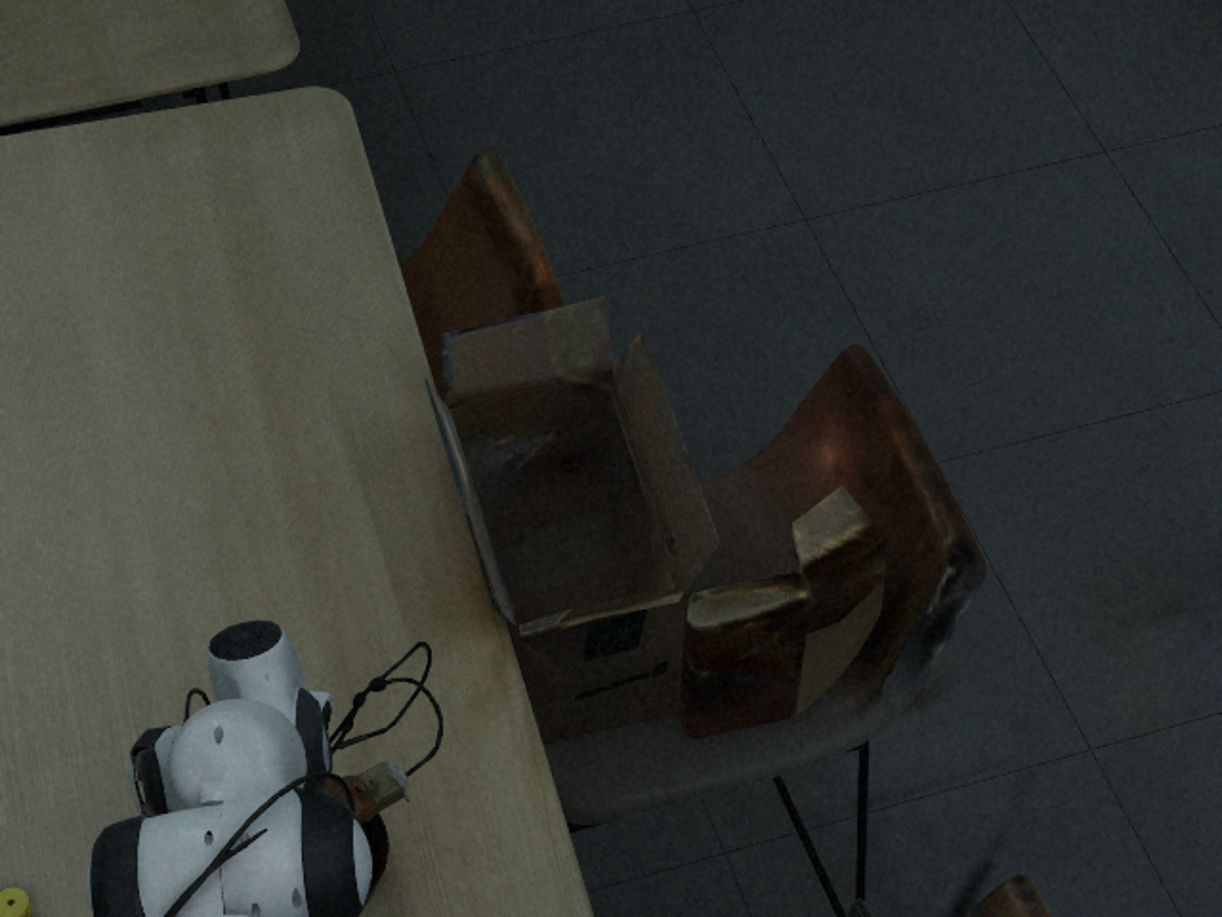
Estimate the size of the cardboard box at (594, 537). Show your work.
Real size: about 50.6 cm
Opposite edges: (527, 315), (650, 720)
Apparent size = sqrt((650 - 527)^2 + (720 - 315)^2) = 423 px
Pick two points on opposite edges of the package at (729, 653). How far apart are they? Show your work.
Real size: about 14.5 cm
Opposite edges: (683, 649), (801, 660)
Apparent size = sqrt((801 - 683)^2 + (660 - 649)^2) = 119 px
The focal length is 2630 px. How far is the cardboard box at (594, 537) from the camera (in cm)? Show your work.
Depth = focal length * real size / apparent size = 2630 * 50.6 / 423 = 314.6 cm
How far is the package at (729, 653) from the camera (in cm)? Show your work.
Depth = focal length * real size / apparent size = 2630 * 14.5 / 119 = 320.5 cm
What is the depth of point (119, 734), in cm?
283.8
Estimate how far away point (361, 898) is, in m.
2.037
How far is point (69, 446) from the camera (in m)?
3.094
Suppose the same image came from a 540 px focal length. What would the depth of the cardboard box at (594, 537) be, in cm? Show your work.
Depth = focal length * real size / apparent size = 540 * 50.6 / 423 = 64.6 cm
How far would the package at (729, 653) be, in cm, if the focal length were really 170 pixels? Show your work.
Depth = focal length * real size / apparent size = 170 * 14.5 / 119 = 20.7 cm
